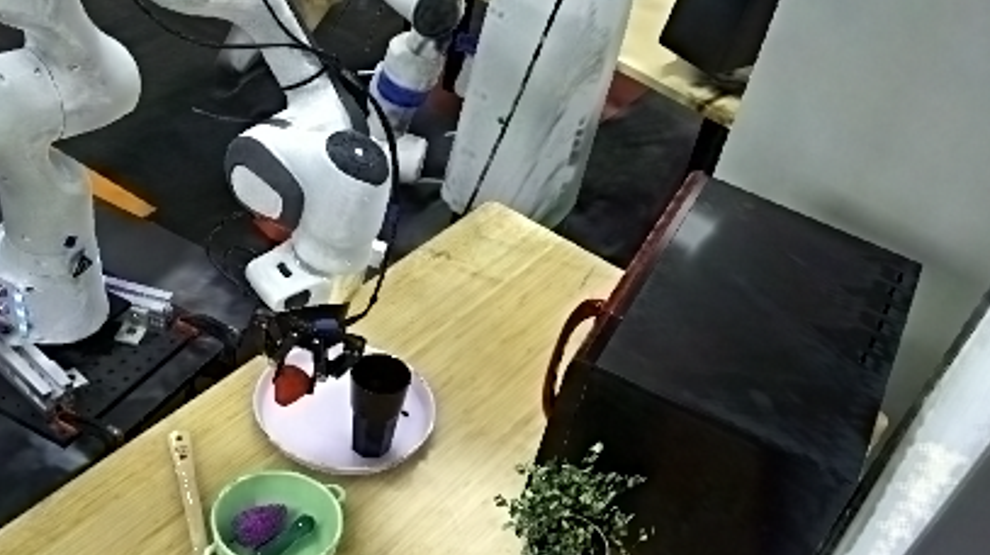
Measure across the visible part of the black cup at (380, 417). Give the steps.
True span ≈ 13.8 cm
Opposite edges: (380, 353), (380, 457)
Span in the image = 457 − 353 = 104 px
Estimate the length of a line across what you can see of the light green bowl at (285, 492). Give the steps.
True span ≈ 15.1 cm
Opposite edges: (211, 516), (338, 541)
Span in the image = √((338 − 211)² + (541 − 516)²) = 129 px
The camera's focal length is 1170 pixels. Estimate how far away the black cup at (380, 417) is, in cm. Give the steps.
Distance from the camera = focal length × true span / span in the image = 1170 × 13.8 / 104 = 155.2 cm
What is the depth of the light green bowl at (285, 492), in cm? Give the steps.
Distance from the camera = focal length × true span / span in the image = 1170 × 15.1 / 129 = 137.0 cm
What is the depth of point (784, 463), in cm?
128.5
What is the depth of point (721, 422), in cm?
129.3
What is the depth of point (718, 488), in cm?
134.6
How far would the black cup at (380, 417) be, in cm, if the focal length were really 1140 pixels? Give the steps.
Distance from the camera = focal length × true span / span in the image = 1140 × 13.8 / 104 = 151.3 cm
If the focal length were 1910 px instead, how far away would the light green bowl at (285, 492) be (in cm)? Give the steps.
Distance from the camera = focal length × true span / span in the image = 1910 × 15.1 / 129 = 223.6 cm
